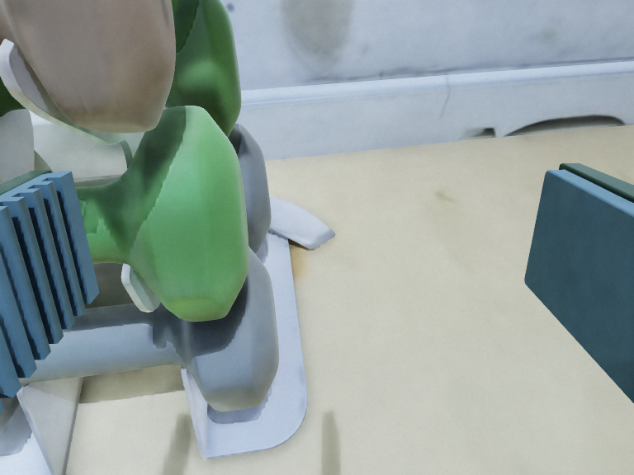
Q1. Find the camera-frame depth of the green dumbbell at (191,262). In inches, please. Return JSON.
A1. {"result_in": 6}

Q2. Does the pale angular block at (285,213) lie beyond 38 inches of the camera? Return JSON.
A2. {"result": false}

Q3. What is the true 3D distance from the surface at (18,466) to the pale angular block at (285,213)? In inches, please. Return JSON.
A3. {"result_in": 10}

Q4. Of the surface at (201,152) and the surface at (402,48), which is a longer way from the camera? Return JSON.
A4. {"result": "surface at (402,48)"}

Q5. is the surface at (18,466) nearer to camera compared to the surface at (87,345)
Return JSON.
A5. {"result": false}

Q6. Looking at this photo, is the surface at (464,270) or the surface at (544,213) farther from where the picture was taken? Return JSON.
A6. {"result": "surface at (464,270)"}

